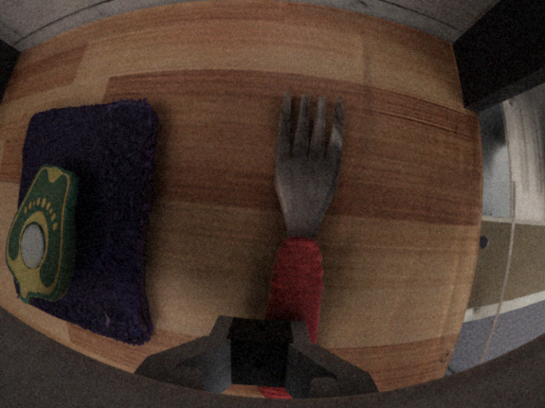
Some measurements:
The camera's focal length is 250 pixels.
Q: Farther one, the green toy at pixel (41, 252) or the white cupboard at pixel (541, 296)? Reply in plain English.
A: The white cupboard, I'd say.
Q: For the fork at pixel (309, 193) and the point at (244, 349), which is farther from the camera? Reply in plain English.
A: The more distant is the fork at pixel (309, 193).
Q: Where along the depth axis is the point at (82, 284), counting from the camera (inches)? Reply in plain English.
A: Roughly 3.4 inches.
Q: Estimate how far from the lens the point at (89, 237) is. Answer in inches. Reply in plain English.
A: Approximately 3.3 inches.
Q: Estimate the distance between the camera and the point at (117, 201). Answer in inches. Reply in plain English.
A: Around 3.3 inches.
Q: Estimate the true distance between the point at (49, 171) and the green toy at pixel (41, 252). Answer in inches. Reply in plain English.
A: Around 1.3 inches.
